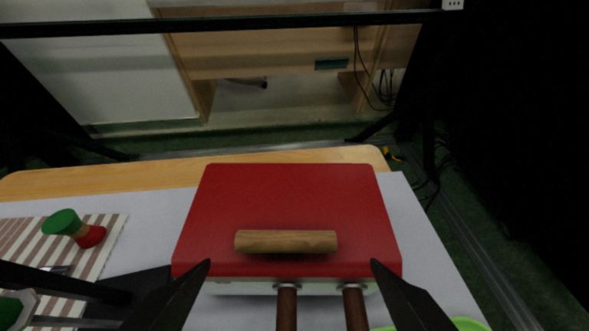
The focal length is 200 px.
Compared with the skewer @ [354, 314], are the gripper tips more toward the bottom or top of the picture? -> Top
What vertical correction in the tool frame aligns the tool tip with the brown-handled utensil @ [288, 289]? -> Down: 6 centimeters
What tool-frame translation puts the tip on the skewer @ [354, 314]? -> Right: 5 centimeters; down: 8 centimeters; forward: 2 centimeters
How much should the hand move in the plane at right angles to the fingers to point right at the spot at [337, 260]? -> Right: 4 centimeters; down: 3 centimeters
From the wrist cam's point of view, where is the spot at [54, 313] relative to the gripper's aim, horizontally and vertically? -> Left: 29 centimeters; down: 14 centimeters
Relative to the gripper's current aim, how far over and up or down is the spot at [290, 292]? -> Left: 0 centimeters; down: 7 centimeters
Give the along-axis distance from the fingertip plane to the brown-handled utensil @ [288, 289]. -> 4 centimeters
